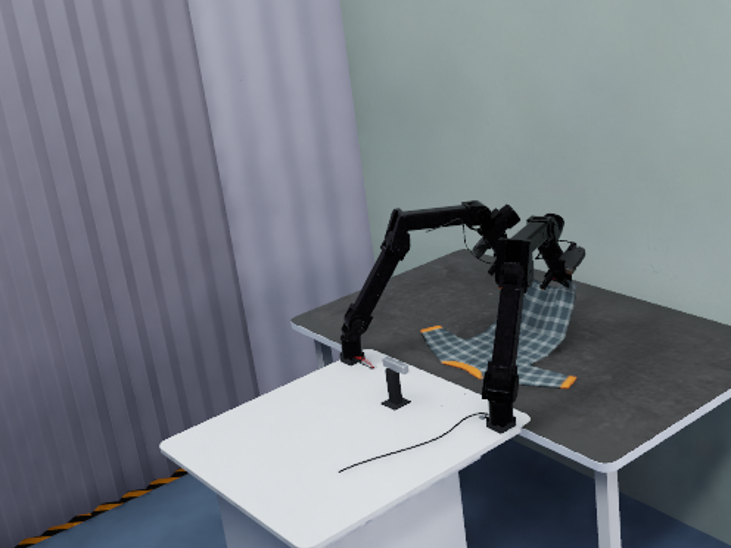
> How far is the surface at (x=467, y=159) located from the surface at (x=182, y=461) in feet? Leave out the unit.
5.2
> How far is the surface at (x=100, y=133) located from the surface at (x=227, y=186) in feet? Leave out the unit.
1.8
> How far is the surface at (x=179, y=346) located from the surface at (x=274, y=87) in feet? Leave out the unit.
3.5
